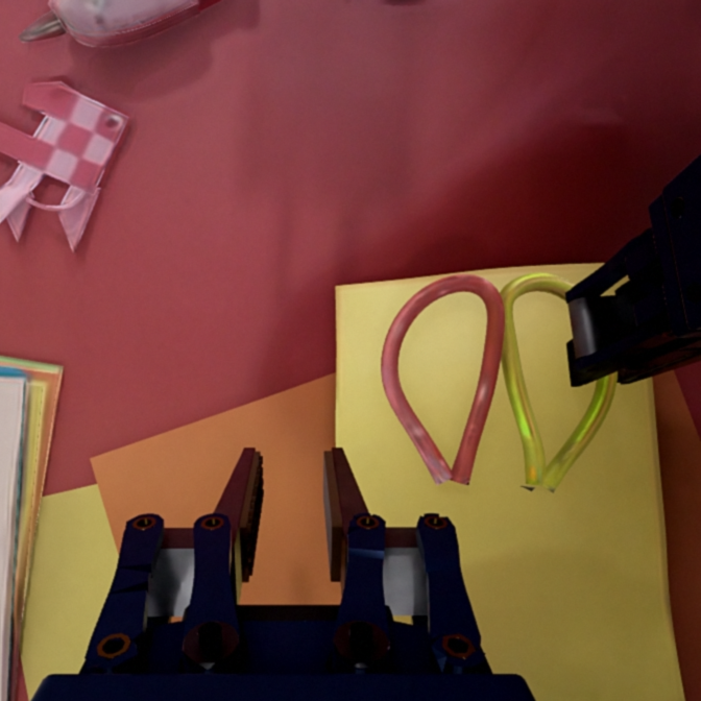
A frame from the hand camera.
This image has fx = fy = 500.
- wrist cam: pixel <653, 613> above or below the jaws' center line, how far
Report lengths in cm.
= 7.7 down
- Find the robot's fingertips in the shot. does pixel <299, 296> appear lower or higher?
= higher
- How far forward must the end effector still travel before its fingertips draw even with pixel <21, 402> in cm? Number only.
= 8.2
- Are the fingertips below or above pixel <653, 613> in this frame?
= above
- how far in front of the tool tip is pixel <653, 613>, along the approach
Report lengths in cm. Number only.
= 1.2
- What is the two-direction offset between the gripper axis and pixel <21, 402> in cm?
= 15.0 left and 0.3 up
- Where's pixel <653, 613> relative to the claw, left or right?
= right
